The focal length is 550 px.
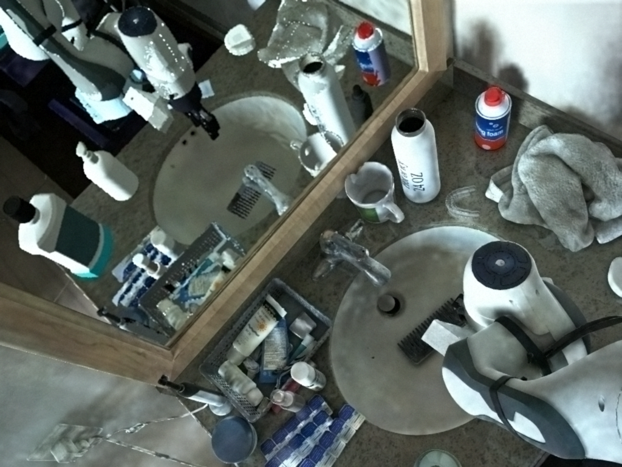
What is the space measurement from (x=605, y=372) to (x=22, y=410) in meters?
0.742

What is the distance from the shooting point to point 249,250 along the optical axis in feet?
3.243

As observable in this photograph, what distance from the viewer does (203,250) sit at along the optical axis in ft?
2.900

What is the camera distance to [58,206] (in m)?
0.626

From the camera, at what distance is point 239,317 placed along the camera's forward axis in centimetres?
107.0

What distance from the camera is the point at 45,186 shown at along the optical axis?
59.9 centimetres

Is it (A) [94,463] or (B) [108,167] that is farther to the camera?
(A) [94,463]

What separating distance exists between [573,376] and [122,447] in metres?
0.874

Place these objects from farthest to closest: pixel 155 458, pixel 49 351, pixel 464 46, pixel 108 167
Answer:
1. pixel 155 458
2. pixel 464 46
3. pixel 49 351
4. pixel 108 167

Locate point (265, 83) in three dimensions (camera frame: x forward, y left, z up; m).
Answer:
(0.765, 0.064, 0.208)

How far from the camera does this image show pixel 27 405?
30.80 inches

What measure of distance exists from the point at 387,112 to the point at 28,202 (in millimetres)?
673

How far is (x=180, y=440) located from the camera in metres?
1.240

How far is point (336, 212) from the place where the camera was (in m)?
1.125

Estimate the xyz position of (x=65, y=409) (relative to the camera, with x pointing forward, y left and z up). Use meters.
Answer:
(0.855, 0.381, -0.273)

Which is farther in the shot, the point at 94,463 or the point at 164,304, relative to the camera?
the point at 94,463

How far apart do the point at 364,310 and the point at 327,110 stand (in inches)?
18.83
